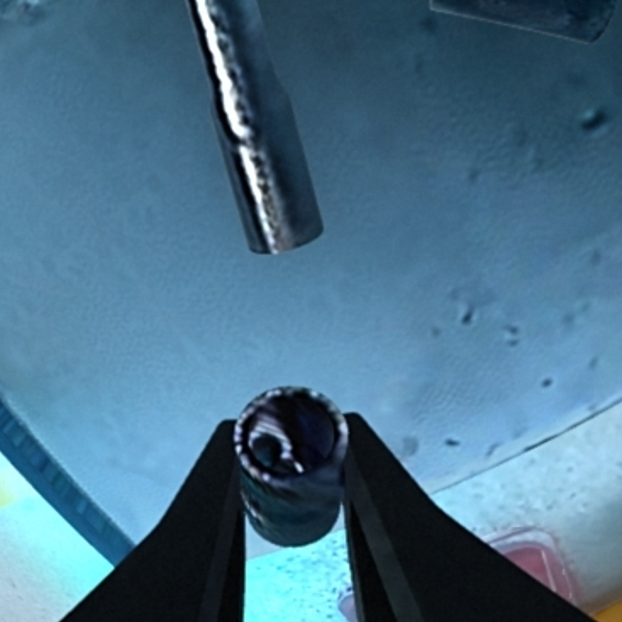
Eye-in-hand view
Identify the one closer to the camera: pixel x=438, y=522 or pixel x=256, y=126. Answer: Pixel x=438, y=522.
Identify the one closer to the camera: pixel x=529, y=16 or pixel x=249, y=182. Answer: Pixel x=529, y=16.
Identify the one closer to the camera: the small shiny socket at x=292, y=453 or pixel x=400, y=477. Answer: Pixel x=400, y=477.
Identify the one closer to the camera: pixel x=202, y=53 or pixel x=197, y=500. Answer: Pixel x=197, y=500.
